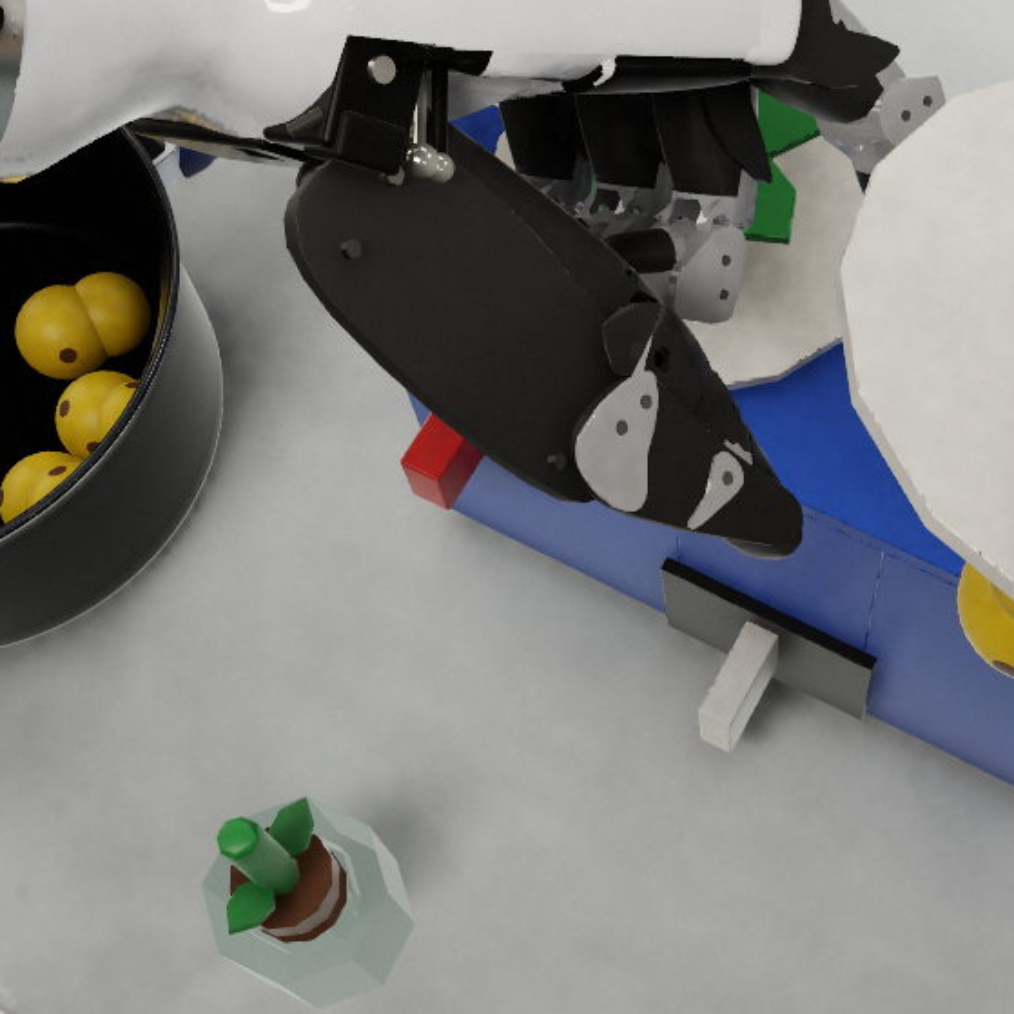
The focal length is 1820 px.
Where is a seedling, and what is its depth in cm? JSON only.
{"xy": [278, 891], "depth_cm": 45.7}
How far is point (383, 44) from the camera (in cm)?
24.9
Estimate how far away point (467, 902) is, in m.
0.518
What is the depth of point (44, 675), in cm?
55.2
